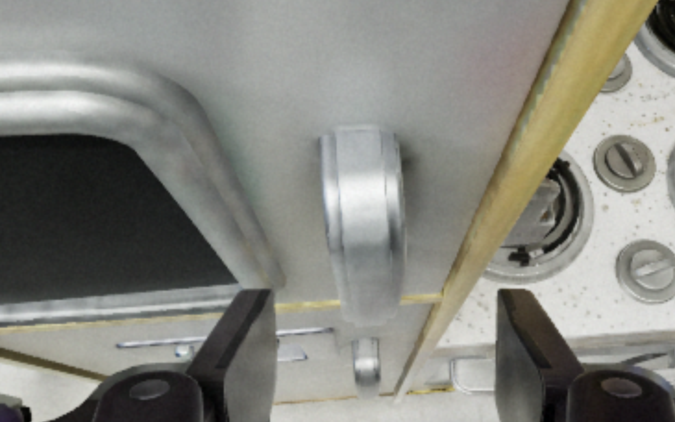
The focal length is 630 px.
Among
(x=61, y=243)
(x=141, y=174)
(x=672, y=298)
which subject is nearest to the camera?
(x=141, y=174)

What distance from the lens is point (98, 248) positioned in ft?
0.695

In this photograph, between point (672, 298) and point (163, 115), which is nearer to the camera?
point (163, 115)

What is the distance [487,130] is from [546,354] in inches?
2.77

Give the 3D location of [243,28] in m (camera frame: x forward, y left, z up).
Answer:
(0.109, 0.016, 0.031)

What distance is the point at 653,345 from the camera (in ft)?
1.866

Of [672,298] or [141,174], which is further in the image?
[672,298]

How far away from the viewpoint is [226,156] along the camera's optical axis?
0.502 ft

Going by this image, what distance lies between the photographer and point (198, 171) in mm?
144

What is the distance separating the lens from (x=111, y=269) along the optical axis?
23.4 centimetres

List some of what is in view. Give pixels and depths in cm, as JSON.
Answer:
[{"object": "hob knob", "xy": [642, 271], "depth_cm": 47.2}]

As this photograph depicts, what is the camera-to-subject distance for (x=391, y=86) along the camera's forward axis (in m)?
0.127

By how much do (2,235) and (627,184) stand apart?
467 mm

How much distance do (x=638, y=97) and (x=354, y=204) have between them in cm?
49.6

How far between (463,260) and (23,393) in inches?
39.62

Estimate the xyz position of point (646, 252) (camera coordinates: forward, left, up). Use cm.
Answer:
(48.6, -24.6, -3.3)

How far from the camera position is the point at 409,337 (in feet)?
1.513

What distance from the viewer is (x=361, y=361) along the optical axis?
440mm
